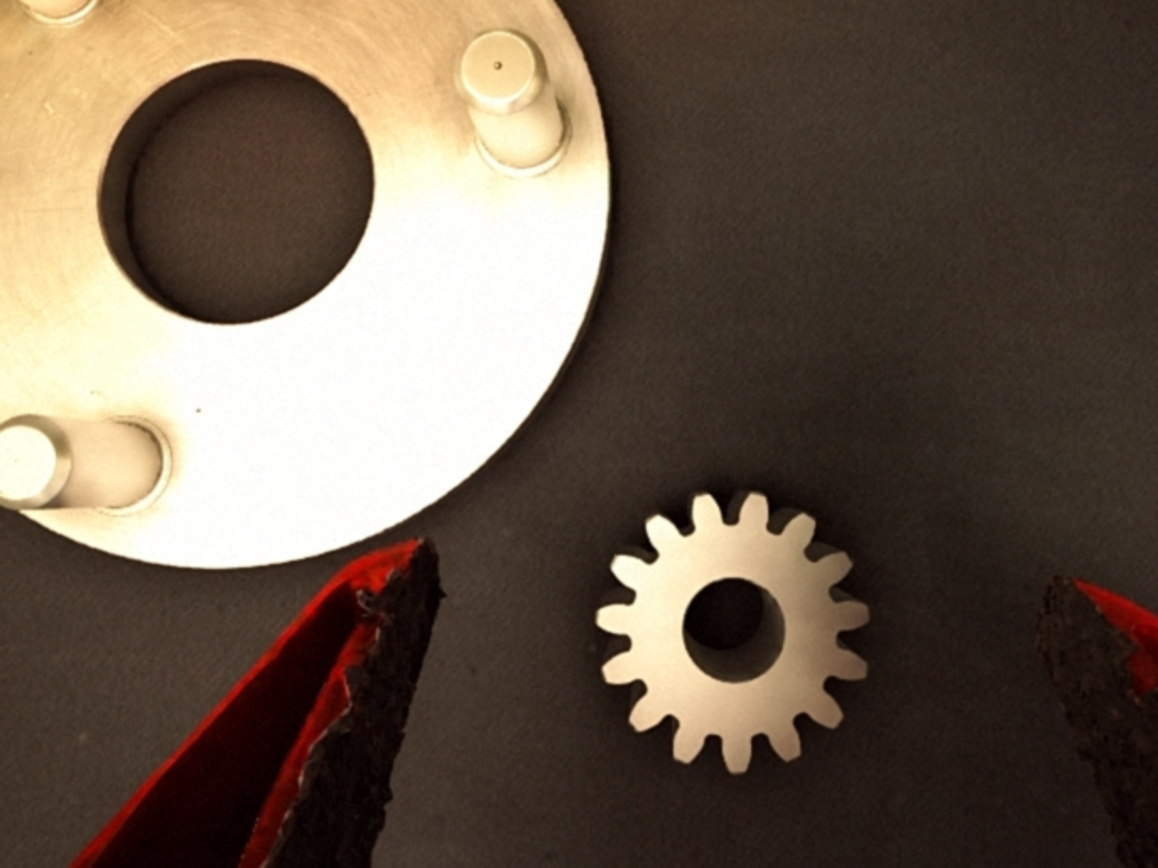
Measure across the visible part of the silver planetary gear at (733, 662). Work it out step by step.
Actual size ≈ 4.4 cm
Edges: (733, 496), (733, 775)
Size in the image = 775 - 496 = 279 px
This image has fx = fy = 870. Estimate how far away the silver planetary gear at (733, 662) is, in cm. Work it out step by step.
Distance = focal length · actual size / size in the image = 870 · 4.4 / 279 = 13.7 cm
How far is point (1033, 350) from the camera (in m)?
0.163
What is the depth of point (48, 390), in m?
0.156
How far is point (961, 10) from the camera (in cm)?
17.1
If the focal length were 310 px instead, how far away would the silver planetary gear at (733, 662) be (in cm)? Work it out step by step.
Distance = focal length · actual size / size in the image = 310 · 4.4 / 279 = 4.9 cm
